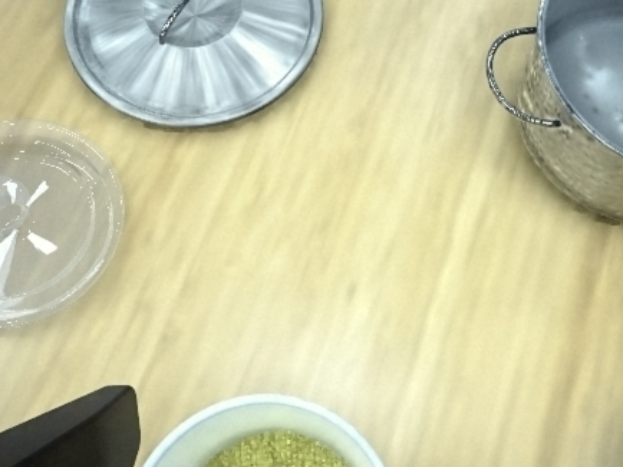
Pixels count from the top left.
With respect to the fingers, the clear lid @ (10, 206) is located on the left.
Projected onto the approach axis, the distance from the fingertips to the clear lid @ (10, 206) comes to 0.162 meters.
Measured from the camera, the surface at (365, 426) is 0.270 meters away.
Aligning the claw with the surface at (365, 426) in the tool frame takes 0.006 meters to the left and 0.085 meters down.
